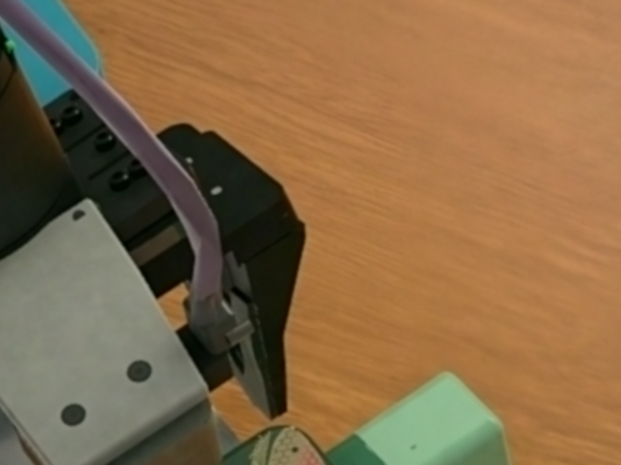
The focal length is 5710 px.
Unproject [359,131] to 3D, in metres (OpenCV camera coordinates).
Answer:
(0.014, -0.029, 1.647)

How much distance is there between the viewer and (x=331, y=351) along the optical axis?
160.8 centimetres

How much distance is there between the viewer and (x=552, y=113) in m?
1.642

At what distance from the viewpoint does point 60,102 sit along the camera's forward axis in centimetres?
152.0

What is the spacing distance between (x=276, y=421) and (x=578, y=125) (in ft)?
0.418

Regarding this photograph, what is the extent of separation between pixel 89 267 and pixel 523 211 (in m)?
0.214

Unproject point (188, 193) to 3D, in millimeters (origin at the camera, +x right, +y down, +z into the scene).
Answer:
(-29, -9, 1352)

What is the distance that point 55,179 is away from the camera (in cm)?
146.6

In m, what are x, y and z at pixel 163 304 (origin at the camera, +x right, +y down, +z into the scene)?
(-0.042, 0.020, 1.623)

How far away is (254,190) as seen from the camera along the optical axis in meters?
1.496

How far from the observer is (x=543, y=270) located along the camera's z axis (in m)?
1.614

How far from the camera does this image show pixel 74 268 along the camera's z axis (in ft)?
4.752

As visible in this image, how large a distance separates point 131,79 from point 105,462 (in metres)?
0.267

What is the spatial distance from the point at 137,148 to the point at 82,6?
36.4 centimetres

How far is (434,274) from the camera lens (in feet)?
5.306

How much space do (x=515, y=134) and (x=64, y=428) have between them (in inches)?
10.33

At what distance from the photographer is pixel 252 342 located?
4.981 ft
